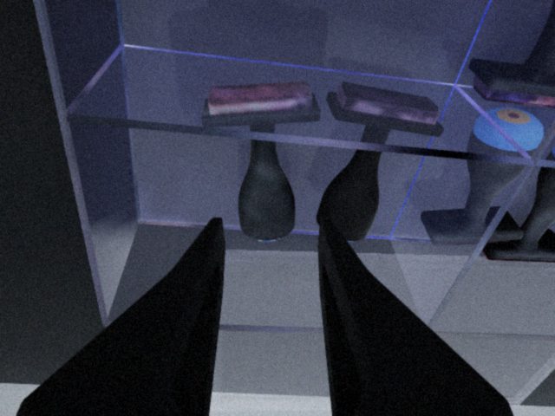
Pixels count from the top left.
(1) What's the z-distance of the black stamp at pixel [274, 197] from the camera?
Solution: 149 mm
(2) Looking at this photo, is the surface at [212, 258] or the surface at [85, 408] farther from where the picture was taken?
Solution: The surface at [212, 258]
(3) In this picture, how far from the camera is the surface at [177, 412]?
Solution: 82 mm
